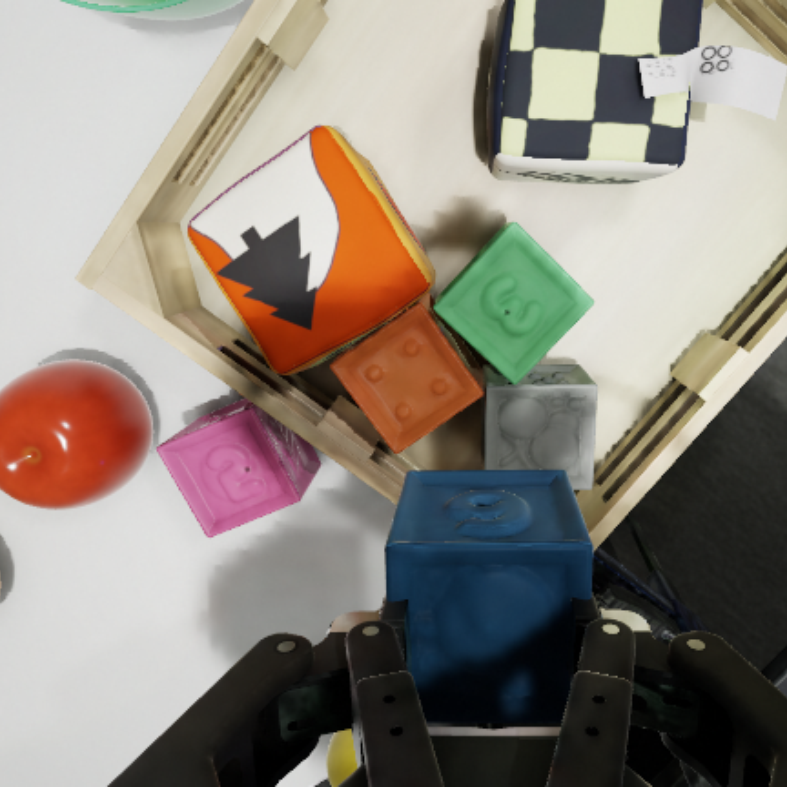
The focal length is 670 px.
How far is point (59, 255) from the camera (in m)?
0.361
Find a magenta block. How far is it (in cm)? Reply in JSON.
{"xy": [241, 452], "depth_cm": 33.4}
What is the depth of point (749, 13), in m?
0.326
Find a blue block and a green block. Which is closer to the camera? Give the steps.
Blue block: pixel (458, 576), depth: about 17.8 cm
Green block: pixel (512, 332), depth: about 31.9 cm
Depths: 17.8 < 31.9
Closer to the camera: blue block
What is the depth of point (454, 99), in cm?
34.1
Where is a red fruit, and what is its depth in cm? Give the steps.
Position in the image: (70, 414)
Opposite edges: (10, 380), (119, 489)
Size in pixels = sqrt((119 - 10)^2 + (489 - 380)^2) = 154 px
Real size: about 7.3 cm
Distance from the camera = focal length * real size / size in pixels = 670 * 7.3 / 154 = 31.8 cm
